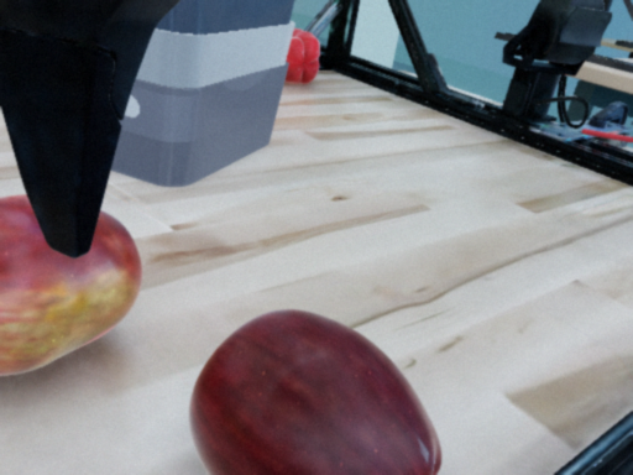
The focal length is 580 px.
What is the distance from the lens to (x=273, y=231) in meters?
0.42

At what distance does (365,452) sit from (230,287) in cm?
19.0

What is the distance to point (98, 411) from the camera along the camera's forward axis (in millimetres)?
246

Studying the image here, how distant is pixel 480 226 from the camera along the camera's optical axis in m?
0.49

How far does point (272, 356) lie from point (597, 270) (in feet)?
1.14

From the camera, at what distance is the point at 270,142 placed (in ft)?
1.98

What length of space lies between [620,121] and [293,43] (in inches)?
18.97

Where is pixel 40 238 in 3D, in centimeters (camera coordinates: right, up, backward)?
(-10.9, 0.0, -23.1)

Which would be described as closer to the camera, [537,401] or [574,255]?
[537,401]

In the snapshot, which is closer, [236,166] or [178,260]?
[178,260]

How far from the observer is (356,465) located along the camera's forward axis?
169 millimetres

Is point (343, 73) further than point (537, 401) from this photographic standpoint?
Yes

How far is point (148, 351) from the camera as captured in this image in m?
0.28

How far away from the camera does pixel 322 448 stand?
0.557 feet

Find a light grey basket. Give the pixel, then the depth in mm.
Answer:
(271, 43), 511 mm

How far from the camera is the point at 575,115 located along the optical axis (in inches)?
69.44

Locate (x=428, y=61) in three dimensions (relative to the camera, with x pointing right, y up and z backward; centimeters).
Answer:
(16.2, 25.5, -84.4)

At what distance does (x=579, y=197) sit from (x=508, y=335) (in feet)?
1.02
